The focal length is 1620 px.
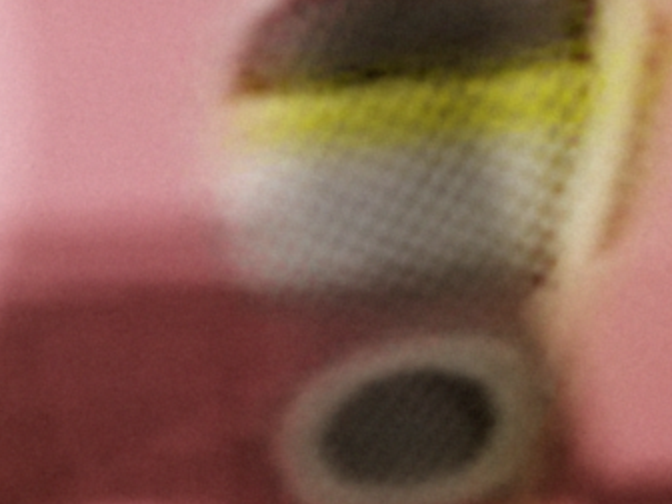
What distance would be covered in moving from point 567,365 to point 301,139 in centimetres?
2.7

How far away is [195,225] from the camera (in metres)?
0.093

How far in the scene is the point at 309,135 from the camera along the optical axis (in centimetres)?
9.0

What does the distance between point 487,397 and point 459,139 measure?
22 millimetres

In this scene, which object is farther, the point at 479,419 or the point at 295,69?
the point at 479,419

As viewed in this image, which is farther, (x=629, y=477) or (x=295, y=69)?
(x=629, y=477)

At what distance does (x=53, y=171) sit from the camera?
8.9 centimetres

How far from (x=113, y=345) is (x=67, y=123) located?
0.057 feet

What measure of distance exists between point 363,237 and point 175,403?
0.018 meters

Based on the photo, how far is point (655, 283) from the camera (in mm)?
101

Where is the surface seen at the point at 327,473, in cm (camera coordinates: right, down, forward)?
(-0.1, 1.5, 11.0)

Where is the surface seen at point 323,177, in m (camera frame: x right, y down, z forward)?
(-0.001, -0.004, 0.092)

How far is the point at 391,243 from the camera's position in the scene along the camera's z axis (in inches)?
3.79

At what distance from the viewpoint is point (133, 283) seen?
96 mm

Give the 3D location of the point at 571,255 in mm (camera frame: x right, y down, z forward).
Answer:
(14, 0, 99)

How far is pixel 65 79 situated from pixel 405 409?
0.113 ft

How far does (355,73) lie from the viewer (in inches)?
3.44

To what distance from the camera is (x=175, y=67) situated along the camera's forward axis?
8.6cm

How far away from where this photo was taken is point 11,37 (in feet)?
0.273
